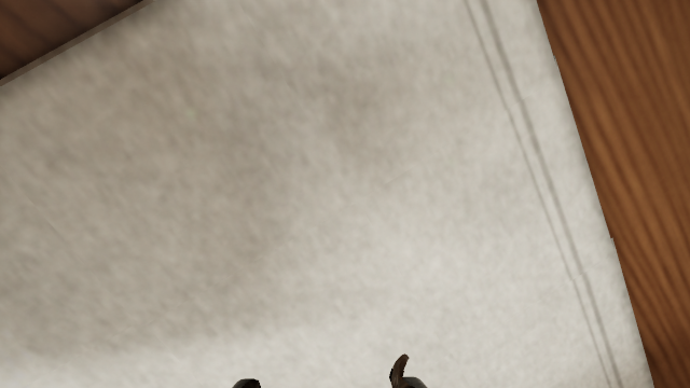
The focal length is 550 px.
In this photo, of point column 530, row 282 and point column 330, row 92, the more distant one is point column 530, row 282.
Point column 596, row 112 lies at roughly 170 millimetres from the camera.
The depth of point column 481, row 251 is 173 millimetres.
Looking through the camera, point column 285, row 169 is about 145 millimetres away.
